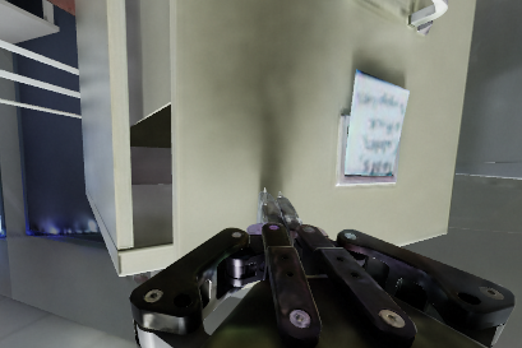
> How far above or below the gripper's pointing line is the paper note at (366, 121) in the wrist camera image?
Estimate: 5.1 cm up.
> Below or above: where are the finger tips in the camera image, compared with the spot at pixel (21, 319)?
The finger tips appear above the spot at pixel (21, 319) in the camera image.
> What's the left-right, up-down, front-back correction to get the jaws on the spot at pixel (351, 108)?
It needs 6.5 cm right, 6.1 cm up and 5.1 cm forward.
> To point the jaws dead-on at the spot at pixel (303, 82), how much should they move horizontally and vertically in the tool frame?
2.3 cm right and 7.9 cm up, then it's aligned.
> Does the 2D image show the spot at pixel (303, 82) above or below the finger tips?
In the 2D image, the spot at pixel (303, 82) is above the finger tips.
